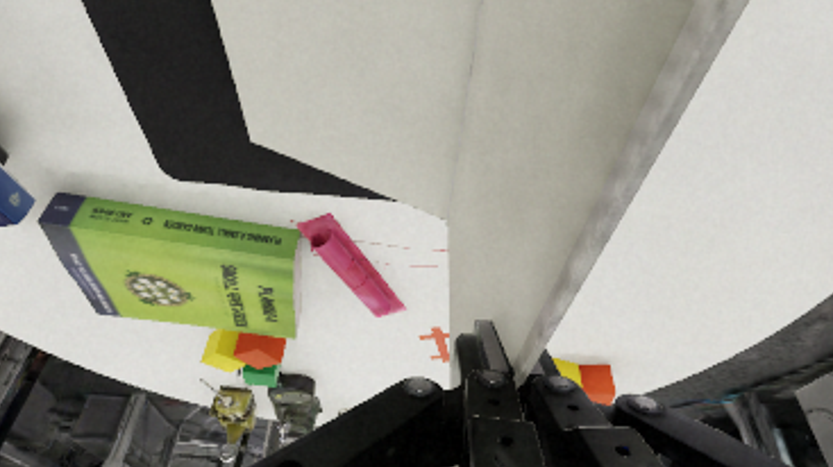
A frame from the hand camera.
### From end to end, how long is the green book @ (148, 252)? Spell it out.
Two hundred sixty-three millimetres

